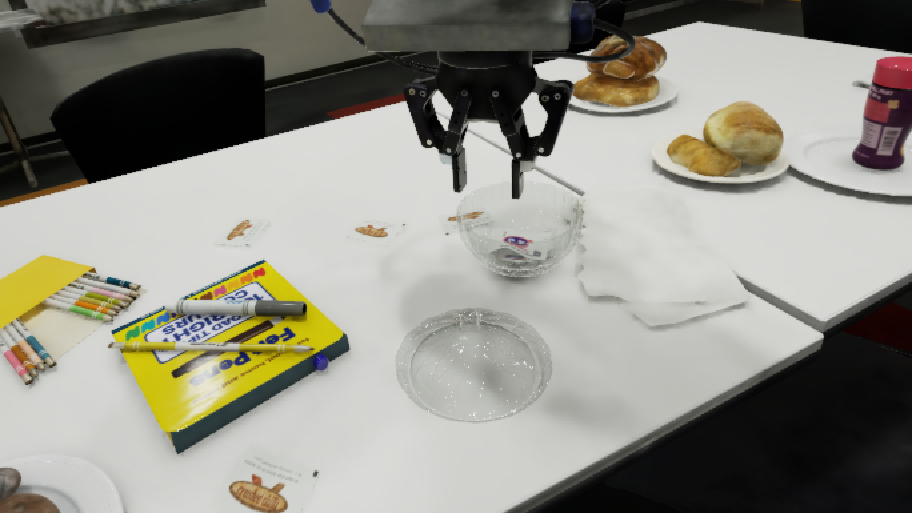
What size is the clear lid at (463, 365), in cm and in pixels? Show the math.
Actual size ≈ 12.4 cm
Opposite edges: (396, 365), (552, 365)
Size in the image = 552 − 396 = 156 px
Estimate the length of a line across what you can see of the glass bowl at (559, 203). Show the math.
Actual size ≈ 11.5 cm
Opposite edges: (459, 229), (581, 229)
Size in the image = 581 − 459 = 122 px
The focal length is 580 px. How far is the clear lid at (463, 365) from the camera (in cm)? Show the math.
Distance from the camera = focal length × actual size ÷ size in the image = 580 × 12.4 ÷ 156 = 46.1 cm
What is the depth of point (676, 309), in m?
0.510
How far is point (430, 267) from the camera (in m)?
0.614
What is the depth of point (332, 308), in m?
0.572
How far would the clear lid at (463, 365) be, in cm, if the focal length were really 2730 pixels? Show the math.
Distance from the camera = focal length × actual size ÷ size in the image = 2730 × 12.4 ÷ 156 = 217.0 cm
